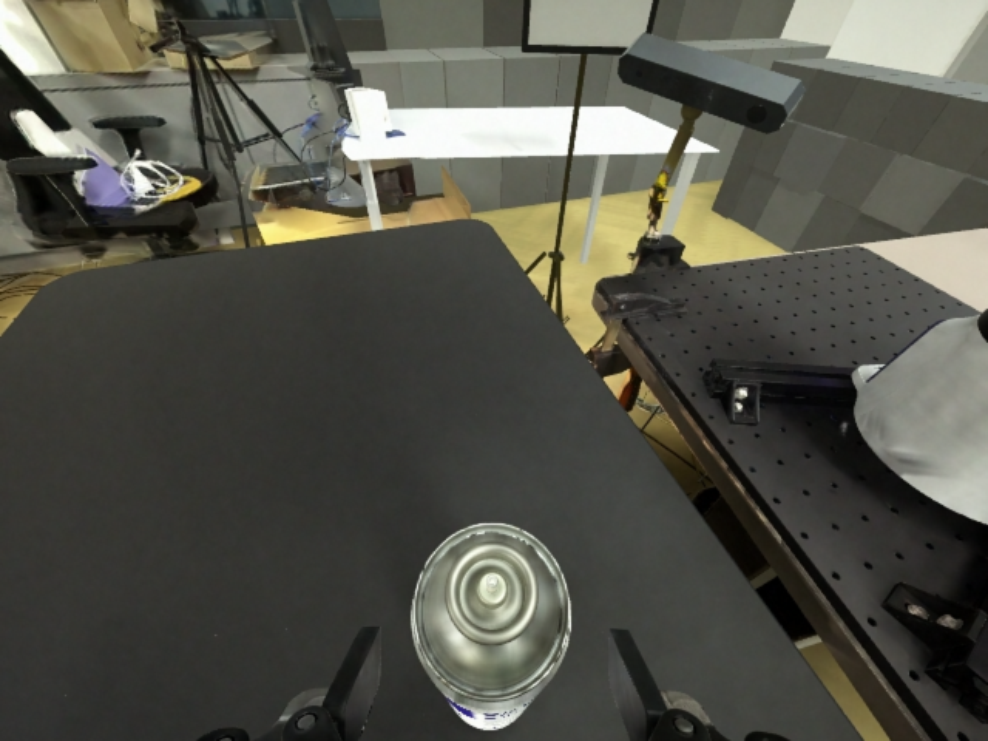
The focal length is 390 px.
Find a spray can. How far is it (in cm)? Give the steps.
Position in the image: (487, 647)
Opposite edges: (426, 670), (560, 568)
Span in the image = √((560 − 426)² + (670 − 568)²) = 168 px
Actual span ≈ 5.8 cm
Depth = focal length × actual span / span in the image = 390 × 5.8 / 168 = 13.5 cm
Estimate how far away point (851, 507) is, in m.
0.33
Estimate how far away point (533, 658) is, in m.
0.13
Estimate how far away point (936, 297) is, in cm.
54.1
